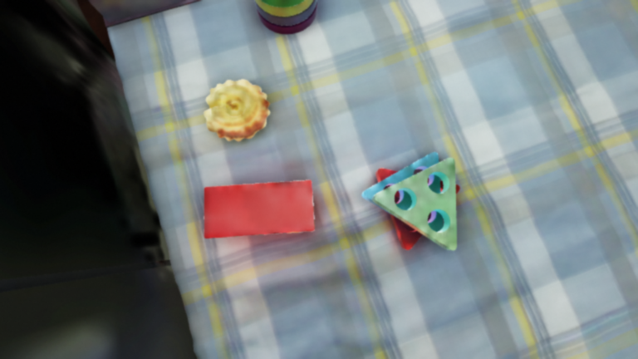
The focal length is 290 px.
Determine whether the grey-purple round block at (286, 19) is located at a distance greater than 20 in from the camera. Format: JSON
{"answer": false}
Judge whether the red rectangular block at (293, 201) lies more than 10 in away from the camera. Format: JSON
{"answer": false}
Can you tell how far the surface at (635, 152) is from the camera, in inches? Format: JSON
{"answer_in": 7.6}
Can you tell how far the green triangle block at (383, 199) is from the camera, in inches? Format: JSON
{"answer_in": 6.4}
Estimate the distance from the camera to the round baked good at (240, 120). I need it in inches. Format: JSON
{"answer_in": 7.3}
